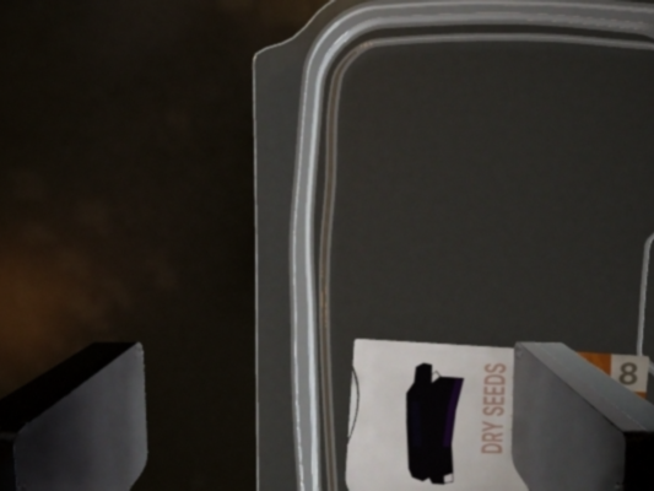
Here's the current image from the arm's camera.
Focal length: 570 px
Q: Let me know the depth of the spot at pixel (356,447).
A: 17.3 centimeters
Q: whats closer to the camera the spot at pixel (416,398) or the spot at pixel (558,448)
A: the spot at pixel (558,448)
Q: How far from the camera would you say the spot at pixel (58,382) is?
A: 7.5 centimeters
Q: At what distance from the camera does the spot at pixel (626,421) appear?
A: 6.1 centimeters
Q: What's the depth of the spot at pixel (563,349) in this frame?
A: 8.9 centimeters
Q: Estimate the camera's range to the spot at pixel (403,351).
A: 17.0 centimeters
